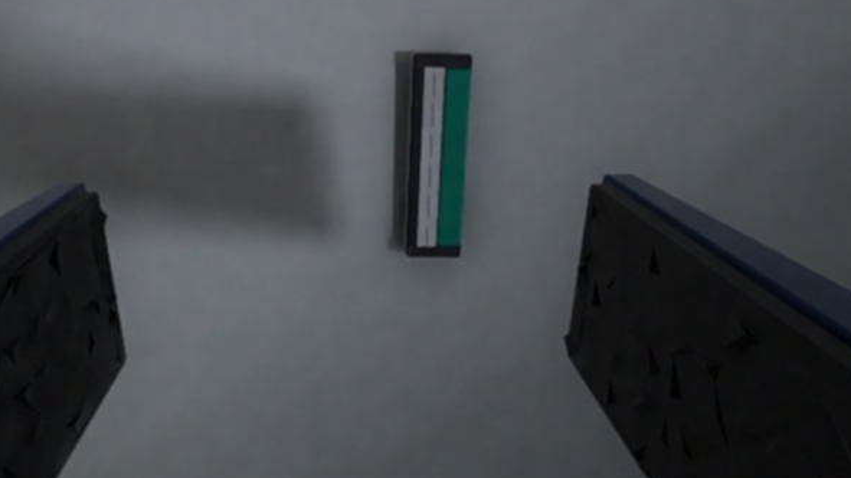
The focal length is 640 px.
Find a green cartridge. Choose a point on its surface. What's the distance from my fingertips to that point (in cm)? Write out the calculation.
Where the fingertips would meet: pixel (345, 276), depth ≈ 8.7 cm
Green cartridge: pixel (441, 157), depth ≈ 12.1 cm
Ahead = object depth - fingertip depth = 12.1 - 8.7 = 3.4 cm
Right of the fingertips ≈ 1.8 cm
Down from the fingertips ≈ -2.3 cm
Total distance = √(ahead² + right² + down²) = √(3.4² + 1.8² + (-2.3)²) = 4.5 cm
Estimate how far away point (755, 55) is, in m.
0.12
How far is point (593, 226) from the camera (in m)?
0.08
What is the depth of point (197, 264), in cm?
13.1
